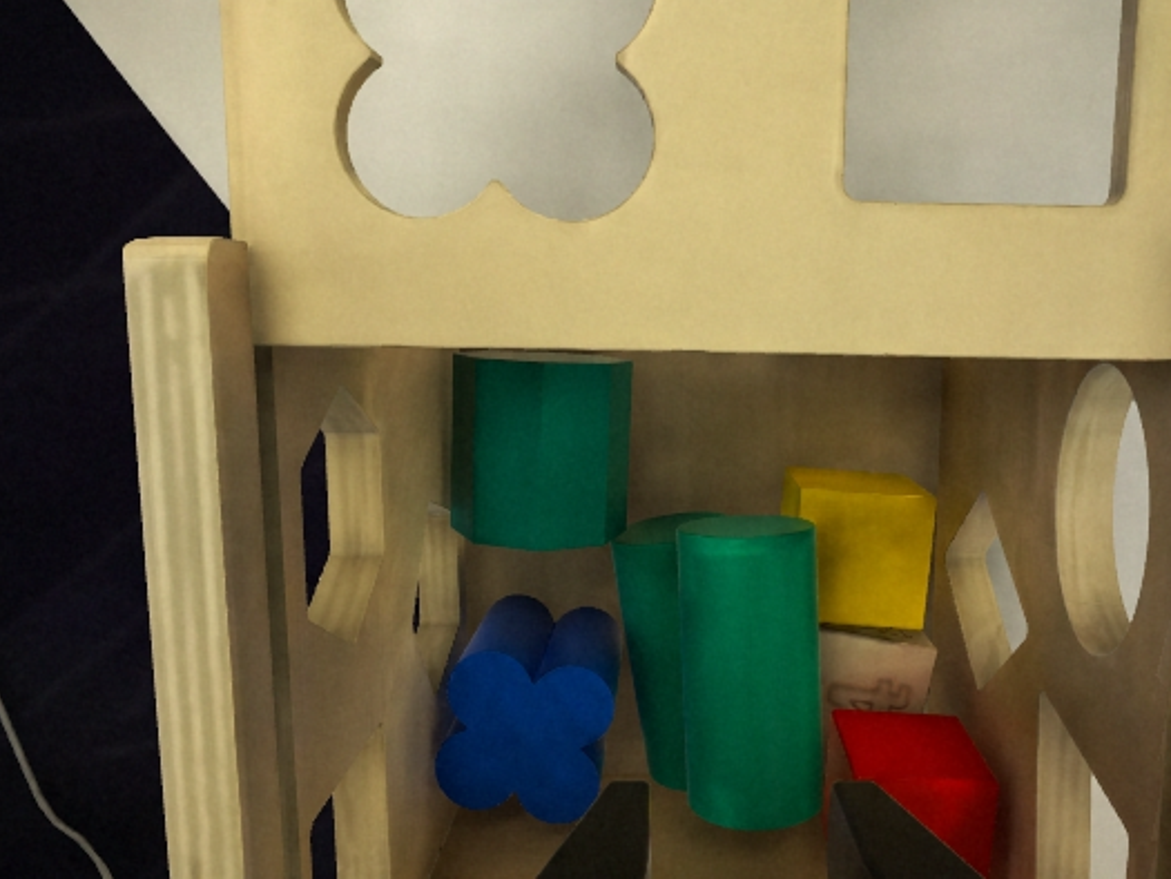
Give me the width of the blue clover block at pixel (516, 706), please. (in cm) Format: JSON
=> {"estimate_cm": 3.5}
How long is the green cylinder at pixel (752, 777) in reality, in cm? Format: JSON
=> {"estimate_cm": 6.3}
Let's figure out how wide the green cylinder at pixel (752, 777) is. (in cm) Format: JSON
=> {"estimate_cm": 2.8}
Give me the width of the green prism block at pixel (549, 491), please. (in cm) Format: JSON
=> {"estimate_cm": 4.0}
